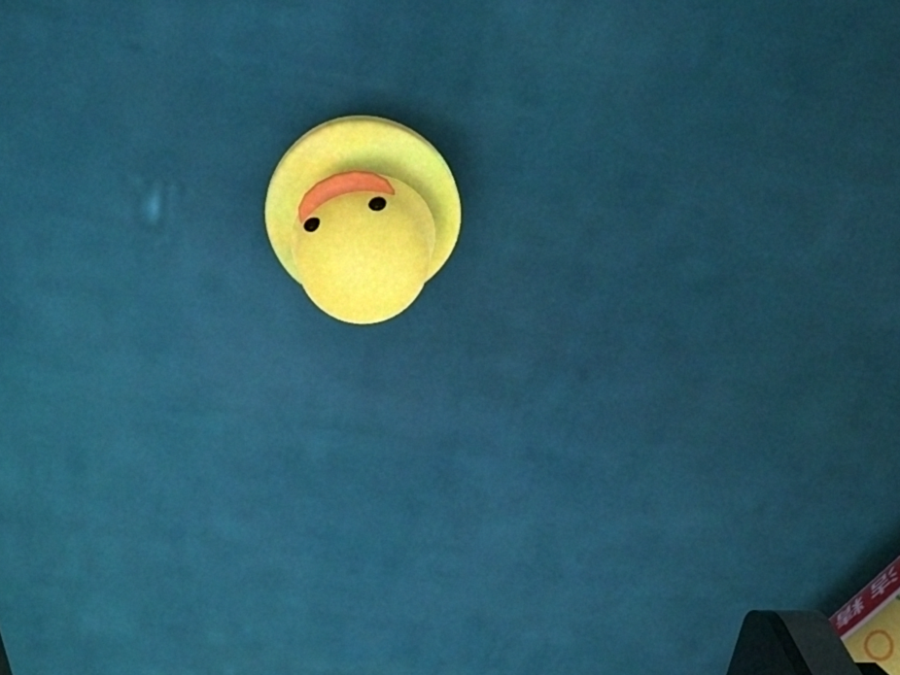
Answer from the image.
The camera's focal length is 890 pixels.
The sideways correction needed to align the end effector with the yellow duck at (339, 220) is 0.5 cm left.
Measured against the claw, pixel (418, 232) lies right.
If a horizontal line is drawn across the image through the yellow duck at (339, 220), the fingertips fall below it.
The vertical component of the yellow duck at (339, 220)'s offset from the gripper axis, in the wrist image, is 1.1 cm up.
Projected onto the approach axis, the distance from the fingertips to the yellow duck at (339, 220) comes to 10.1 cm.
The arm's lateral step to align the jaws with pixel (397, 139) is 0.8 cm right.
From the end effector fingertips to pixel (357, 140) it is 13.1 cm.
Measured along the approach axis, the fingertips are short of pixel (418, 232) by 10.5 cm.
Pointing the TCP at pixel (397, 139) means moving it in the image up.
